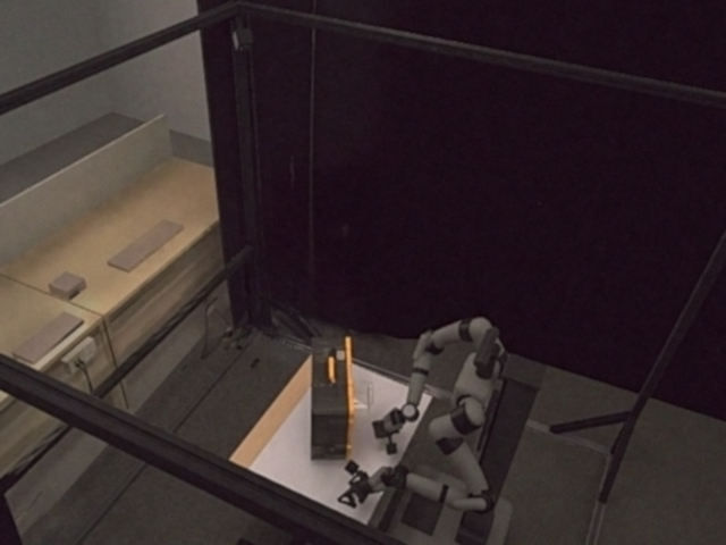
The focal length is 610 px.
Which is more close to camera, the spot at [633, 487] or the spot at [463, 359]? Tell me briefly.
Looks like the spot at [633, 487].
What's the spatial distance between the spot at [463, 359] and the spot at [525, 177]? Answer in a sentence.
I'd say 1.20 meters.
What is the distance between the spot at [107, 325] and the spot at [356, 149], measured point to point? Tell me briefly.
Straight line: 1.49 meters.
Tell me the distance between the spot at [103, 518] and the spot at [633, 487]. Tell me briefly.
Best guess: 2.57 meters.
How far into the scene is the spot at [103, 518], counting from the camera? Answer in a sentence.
It's 2.77 meters away.
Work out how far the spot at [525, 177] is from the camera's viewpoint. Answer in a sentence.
I'd estimate 3.08 meters.
